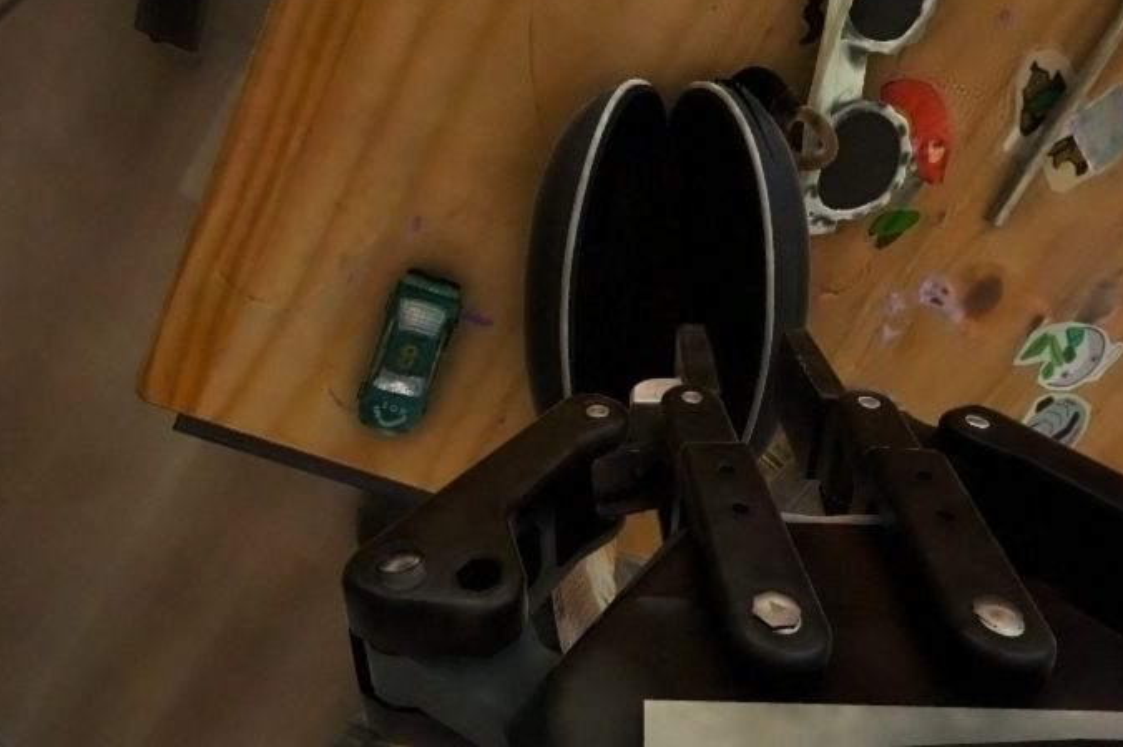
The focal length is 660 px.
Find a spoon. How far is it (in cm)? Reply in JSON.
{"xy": [1015, 178], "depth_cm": 29.3}
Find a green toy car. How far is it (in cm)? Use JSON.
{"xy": [406, 380], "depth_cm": 26.0}
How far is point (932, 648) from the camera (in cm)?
7.8
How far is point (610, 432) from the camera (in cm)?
11.7
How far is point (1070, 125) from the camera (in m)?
0.29
